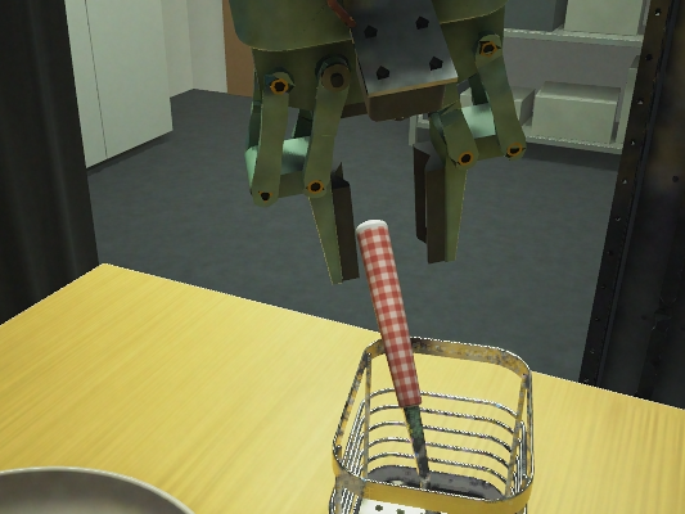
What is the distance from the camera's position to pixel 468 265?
2278 millimetres

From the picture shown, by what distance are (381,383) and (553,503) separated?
0.137 m

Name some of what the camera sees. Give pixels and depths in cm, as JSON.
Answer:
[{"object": "wire cutlery basket", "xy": [397, 494], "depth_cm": 26.7}, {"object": "spoon", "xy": [393, 347], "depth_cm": 33.8}]

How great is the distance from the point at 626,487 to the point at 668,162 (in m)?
0.431

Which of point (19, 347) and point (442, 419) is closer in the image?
point (442, 419)

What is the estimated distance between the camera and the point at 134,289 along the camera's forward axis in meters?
0.603

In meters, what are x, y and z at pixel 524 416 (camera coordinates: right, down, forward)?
(0.114, 0.100, 0.464)

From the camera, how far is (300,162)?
0.931ft

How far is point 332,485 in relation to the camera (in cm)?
40.8

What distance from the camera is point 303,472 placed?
41.7 cm

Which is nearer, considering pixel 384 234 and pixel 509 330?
pixel 384 234

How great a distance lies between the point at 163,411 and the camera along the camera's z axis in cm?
46.2

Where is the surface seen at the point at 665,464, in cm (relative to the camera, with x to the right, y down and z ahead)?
(18.5, 11.9, 42.8)

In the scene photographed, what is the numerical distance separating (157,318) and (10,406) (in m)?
0.130

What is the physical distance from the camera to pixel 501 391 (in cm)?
48.7

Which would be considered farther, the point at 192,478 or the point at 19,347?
the point at 19,347

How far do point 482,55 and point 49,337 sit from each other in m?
0.406

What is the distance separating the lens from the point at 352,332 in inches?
21.63
